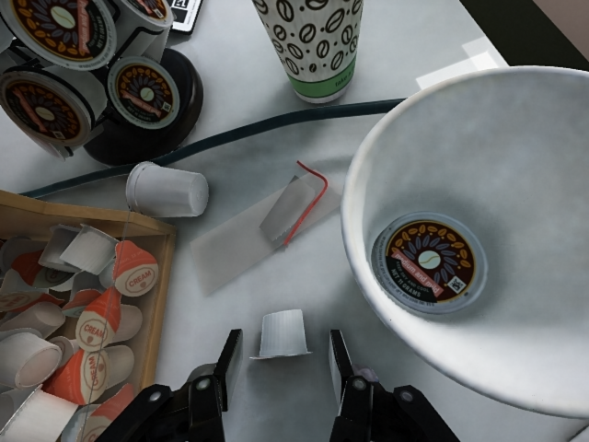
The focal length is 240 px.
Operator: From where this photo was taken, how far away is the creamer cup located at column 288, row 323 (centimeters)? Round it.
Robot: The depth is 15 centimeters.
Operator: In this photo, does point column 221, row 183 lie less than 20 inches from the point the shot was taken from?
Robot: yes
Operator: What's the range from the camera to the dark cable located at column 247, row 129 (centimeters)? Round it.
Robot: The dark cable located at column 247, row 129 sits about 19 centimeters away.
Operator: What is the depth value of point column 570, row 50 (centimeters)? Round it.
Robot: It's about 105 centimeters away.
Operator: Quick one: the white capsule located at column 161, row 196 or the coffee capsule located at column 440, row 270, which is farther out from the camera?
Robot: The white capsule is the more distant one.
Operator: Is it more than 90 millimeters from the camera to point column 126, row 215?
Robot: yes
